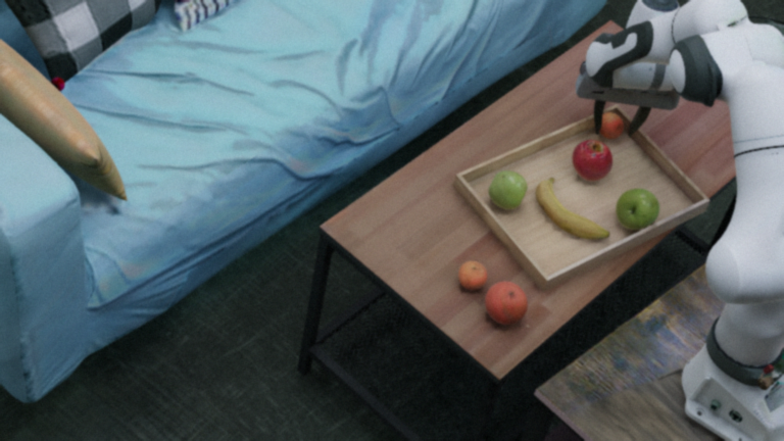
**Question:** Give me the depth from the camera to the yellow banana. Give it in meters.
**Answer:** 2.84 m

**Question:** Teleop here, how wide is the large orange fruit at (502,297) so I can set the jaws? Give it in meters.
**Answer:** 0.08 m

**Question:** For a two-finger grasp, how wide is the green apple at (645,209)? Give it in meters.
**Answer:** 0.08 m

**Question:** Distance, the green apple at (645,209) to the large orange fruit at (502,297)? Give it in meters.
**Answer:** 0.37 m

